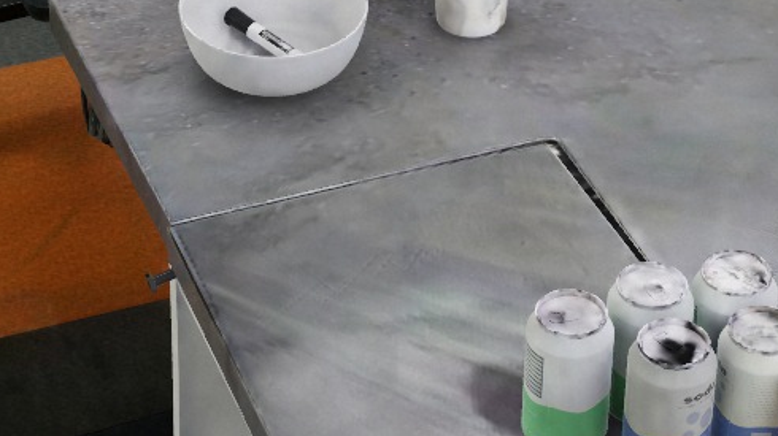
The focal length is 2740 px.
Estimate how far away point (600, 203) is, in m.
2.358
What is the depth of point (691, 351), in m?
2.012
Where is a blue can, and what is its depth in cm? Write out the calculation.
Pixel: (669, 428)
Endpoints: (624, 399), (712, 406)
Size in pixels = sqrt((712 - 624)**2 + (406 - 399)**2) = 88 px
True size ~ 6.6 cm
Distance = focal length * true size / size in pixels = 2740 * 6.6 / 88 = 205.5 cm
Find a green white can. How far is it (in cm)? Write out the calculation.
Pixel: (564, 411)
Endpoints: (524, 370), (611, 375)
Size in pixels = sqrt((611 - 524)**2 + (375 - 370)**2) = 87 px
True size ~ 6.5 cm
Distance = focal length * true size / size in pixels = 2740 * 6.5 / 87 = 204.7 cm
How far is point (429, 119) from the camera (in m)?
2.454
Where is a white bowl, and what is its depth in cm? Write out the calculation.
Pixel: (313, 7)
Endpoints: (181, 25), (365, 25)
Size in pixels = 365 - 181 = 184 px
True size ~ 16.4 cm
Distance = focal length * true size / size in pixels = 2740 * 16.4 / 184 = 244.2 cm
